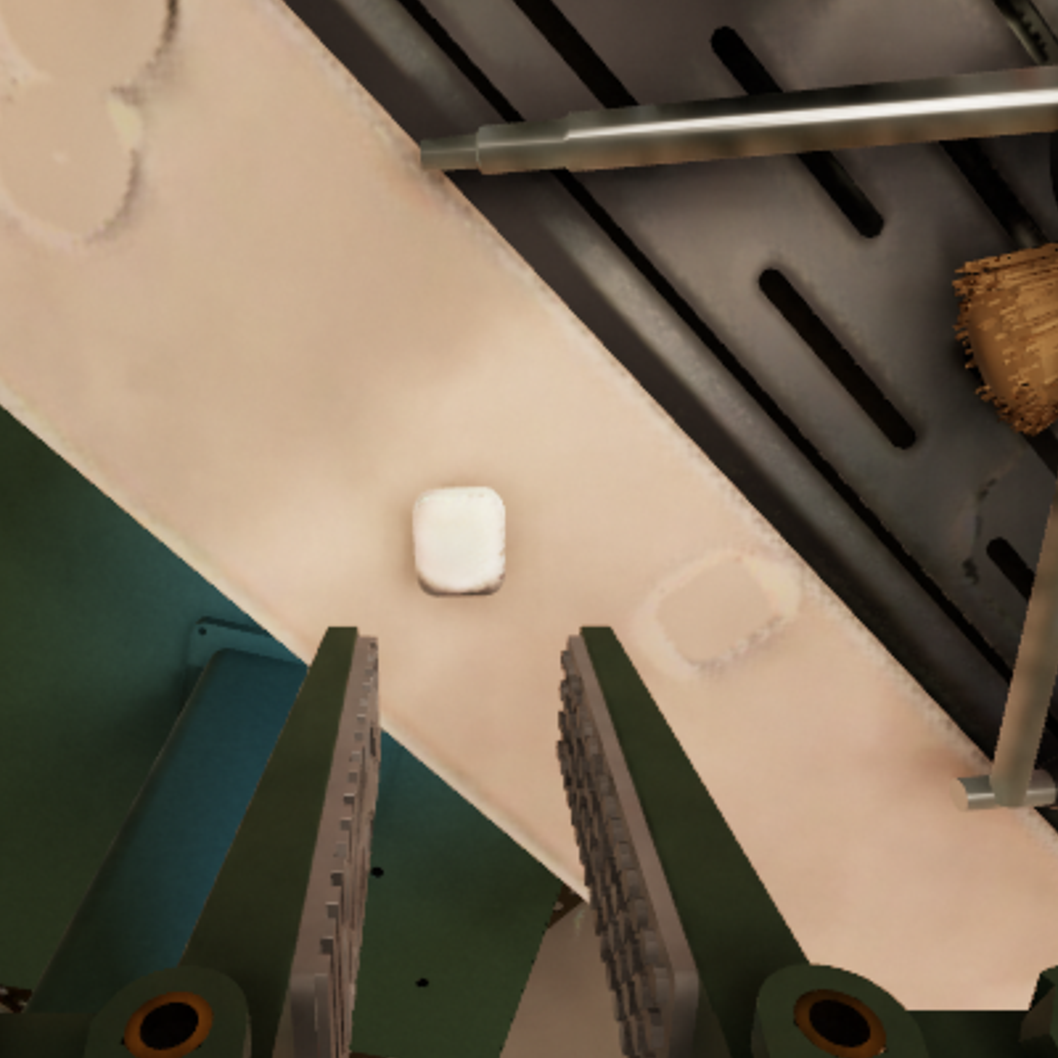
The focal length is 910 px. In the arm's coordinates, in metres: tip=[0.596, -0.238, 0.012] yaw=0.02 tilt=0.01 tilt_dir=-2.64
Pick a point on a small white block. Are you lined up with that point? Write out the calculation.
Small white block: at (453, 522)
Where the gripper would land: (463, 587)
Offset right in the image ≈ -0.003 m
Offset up in the image ≈ 0.017 m
Image right, in the arm's axes = (cos(yaw), sin(yaw)) = (cos(0.02), sin(0.02)) = (1.000, 0.020)
Image up, in the arm's axes = (-sin(yaw), cos(yaw)) = (-0.020, 1.000)
Move = offset right × image right + offset up × image up = -0.003 × (1.000, 0.020) + 0.017 × (-0.020, 1.000) = (-0.003, 0.017) m
Target = tip + move = (0.596, -0.238) + (-0.003, 0.017) = (0.593, -0.221) m
Length of the move = √((-0.003)² + 0.017²) = 0.017 m
Lined up (within 0.02 m)? 0.017 < 0.02, so yes
